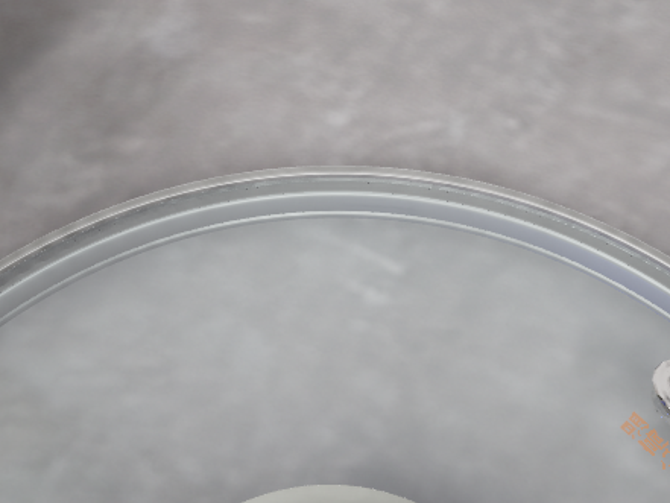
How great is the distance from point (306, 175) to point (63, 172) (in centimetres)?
6.3

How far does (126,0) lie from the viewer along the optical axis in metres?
0.26

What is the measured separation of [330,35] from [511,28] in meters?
0.05

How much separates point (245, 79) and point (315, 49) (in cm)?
2.2

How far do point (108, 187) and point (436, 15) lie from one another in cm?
10.3

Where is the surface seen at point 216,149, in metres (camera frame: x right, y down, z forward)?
(-0.030, -0.026, 0.233)

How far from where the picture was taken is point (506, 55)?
9.86 inches

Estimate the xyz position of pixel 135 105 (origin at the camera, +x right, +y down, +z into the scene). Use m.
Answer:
(-0.052, -0.038, 0.241)

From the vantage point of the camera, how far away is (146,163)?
231mm

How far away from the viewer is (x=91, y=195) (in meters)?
0.23

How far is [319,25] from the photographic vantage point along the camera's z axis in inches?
10.13

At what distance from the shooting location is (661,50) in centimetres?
25.1

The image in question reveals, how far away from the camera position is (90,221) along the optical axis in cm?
20.6

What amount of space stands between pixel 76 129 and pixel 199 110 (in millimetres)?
32

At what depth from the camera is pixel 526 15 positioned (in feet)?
0.85

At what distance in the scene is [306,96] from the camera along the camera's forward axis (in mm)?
243

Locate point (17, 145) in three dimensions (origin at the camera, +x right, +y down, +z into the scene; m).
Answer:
(-0.081, -0.027, 0.234)

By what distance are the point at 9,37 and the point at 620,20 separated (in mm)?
170
